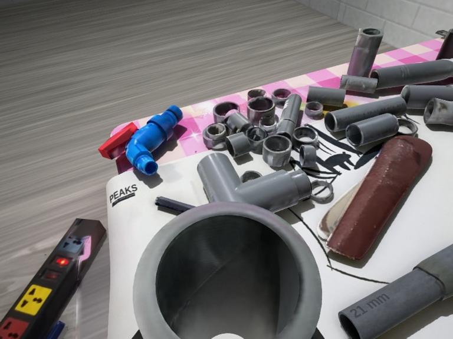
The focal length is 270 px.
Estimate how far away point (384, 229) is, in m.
0.228
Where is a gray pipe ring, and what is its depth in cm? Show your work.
Position in the image: (262, 121)
Endpoints: (259, 124), (276, 124)
Apparent span = 276 - 259 = 17 px
Real span ≈ 2.1 cm
Distance = focal length * real span / apparent span = 270 * 2.1 / 17 = 33.4 cm
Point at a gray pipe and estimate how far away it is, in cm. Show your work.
Position in the image: (397, 75)
Endpoints: (410, 63), (413, 84)
Apparent span = sqrt((413 - 410)^2 + (84 - 63)^2) = 21 px
Real span ≈ 2.7 cm
Distance = focal length * real span / apparent span = 270 * 2.7 / 21 = 34.7 cm
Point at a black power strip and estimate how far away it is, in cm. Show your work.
Position in the image: (74, 245)
Endpoints: (37, 270), (68, 293)
Apparent span = sqrt((68 - 37)^2 + (293 - 270)^2) = 39 px
Real span ≈ 6.8 cm
Distance = focal length * real span / apparent span = 270 * 6.8 / 39 = 47.1 cm
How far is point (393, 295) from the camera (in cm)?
17.2
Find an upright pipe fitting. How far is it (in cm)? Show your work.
Position in the image: (364, 55)
Endpoints: (353, 48), (376, 55)
Apparent span = sqrt((376 - 353)^2 + (55 - 48)^2) = 24 px
Real span ≈ 3.2 cm
Distance = focal length * real span / apparent span = 270 * 3.2 / 24 = 36.0 cm
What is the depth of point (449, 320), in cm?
18.0
